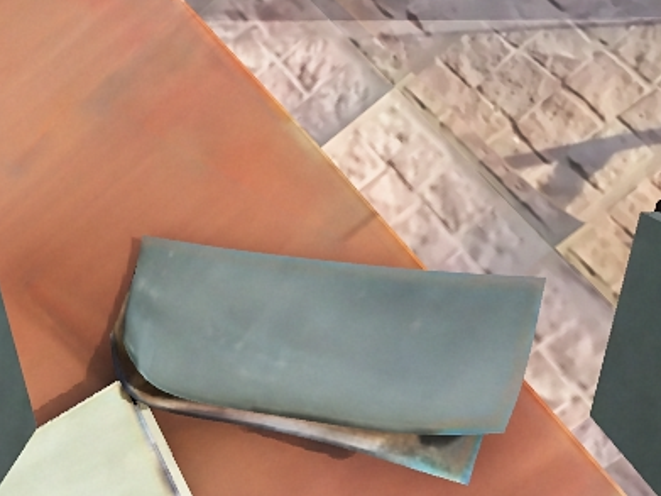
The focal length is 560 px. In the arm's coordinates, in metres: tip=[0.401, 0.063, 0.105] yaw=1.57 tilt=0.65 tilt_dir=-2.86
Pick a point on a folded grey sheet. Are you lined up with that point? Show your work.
Folded grey sheet: pixel (193, 349)
Going straight down, the gripper lands at: (361, 376)
Offset right in the picture: about -0.050 m
Offset up in the picture: about 0.011 m
Picture right, in the arm's axes = (cos(yaw), sin(yaw)) = (cos(1.57), sin(1.57)) = (0.001, 1.000)
Picture up, in the arm's axes = (-sin(yaw), cos(yaw)) = (-1.000, 0.001)
Move = offset right * picture right + offset up * picture up = -0.050 * (0.001, 1.000) + 0.011 * (-1.000, 0.001) = (-0.011, -0.050) m
Goal = tip + move = (0.401, 0.063) + (-0.011, -0.050) = (0.390, 0.013) m
Distance to move = sqrt((-0.011)^2 + (-0.050)^2) = 0.051 m
Lined up (within 0.02 m)? 0.051 >= 0.02, so no
